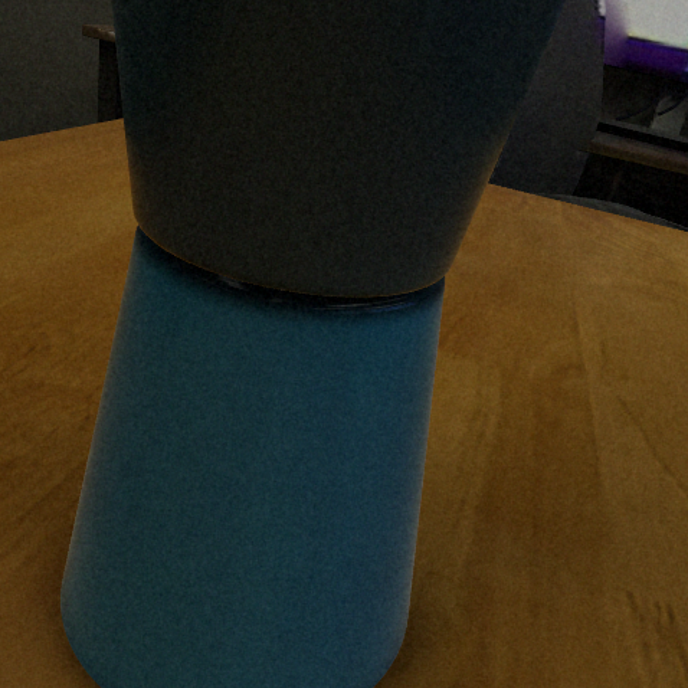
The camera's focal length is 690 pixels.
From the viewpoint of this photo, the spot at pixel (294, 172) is 3.4 inches away.
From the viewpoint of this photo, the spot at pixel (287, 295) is 3.9 inches away.
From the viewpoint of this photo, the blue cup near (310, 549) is 4.5 inches away.
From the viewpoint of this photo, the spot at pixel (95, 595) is 5.0 inches away.
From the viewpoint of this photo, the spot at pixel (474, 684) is 5.8 inches away.
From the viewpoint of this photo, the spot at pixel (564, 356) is 12.2 inches away.
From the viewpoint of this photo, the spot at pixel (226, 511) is 4.4 inches away.
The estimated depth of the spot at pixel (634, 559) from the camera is 7.6 inches.
